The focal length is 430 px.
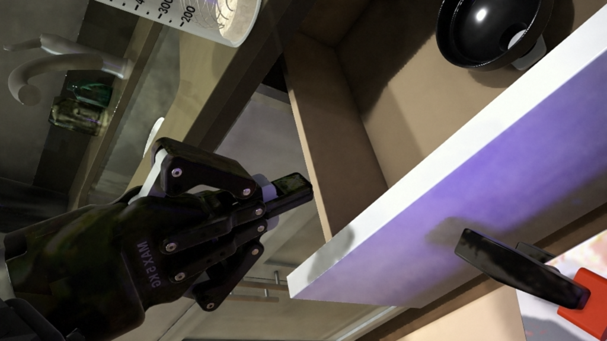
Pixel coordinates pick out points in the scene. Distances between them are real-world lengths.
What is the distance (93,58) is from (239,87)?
0.66 metres

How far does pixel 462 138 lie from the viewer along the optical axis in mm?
234

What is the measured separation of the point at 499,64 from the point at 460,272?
0.17 meters

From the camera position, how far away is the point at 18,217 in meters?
1.27

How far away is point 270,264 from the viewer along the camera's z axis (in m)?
0.81

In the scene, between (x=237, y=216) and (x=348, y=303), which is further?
(x=348, y=303)

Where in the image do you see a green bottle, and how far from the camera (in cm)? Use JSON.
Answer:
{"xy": [85, 87], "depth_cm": 106.4}

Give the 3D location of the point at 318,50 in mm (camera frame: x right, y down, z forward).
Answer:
(19, -161, 566)

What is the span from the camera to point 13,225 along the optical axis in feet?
4.18

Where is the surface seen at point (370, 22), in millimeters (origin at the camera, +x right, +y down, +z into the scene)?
(86, -190, 543)

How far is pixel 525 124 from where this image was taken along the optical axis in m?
0.21

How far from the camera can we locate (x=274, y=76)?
52.0 cm

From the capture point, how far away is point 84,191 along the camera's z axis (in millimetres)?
1181

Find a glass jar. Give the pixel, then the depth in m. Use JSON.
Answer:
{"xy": [80, 117], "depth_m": 1.095}

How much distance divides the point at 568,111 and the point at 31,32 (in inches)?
45.40

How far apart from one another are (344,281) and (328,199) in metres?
0.08

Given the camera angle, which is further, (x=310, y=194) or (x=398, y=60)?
(x=398, y=60)

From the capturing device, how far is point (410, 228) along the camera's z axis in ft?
0.91

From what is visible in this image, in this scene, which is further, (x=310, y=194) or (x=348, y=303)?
(x=348, y=303)
